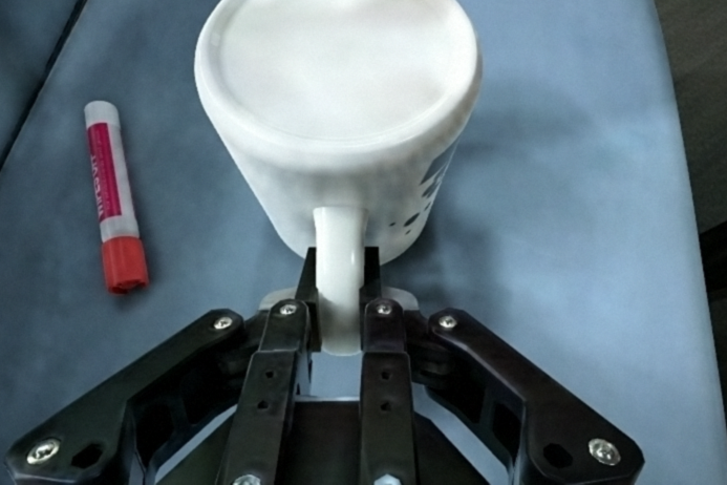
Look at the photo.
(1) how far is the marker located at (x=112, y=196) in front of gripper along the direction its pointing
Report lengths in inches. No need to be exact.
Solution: Only counting the approach direction, the marker located at (x=112, y=196) is forward of the fingertip plane by 2 inches.
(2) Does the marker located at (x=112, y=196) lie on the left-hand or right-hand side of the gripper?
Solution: Relative to the gripper, the marker located at (x=112, y=196) is on the left.
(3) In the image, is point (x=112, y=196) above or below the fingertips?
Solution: Point (x=112, y=196) appears above the fingertips in the image.
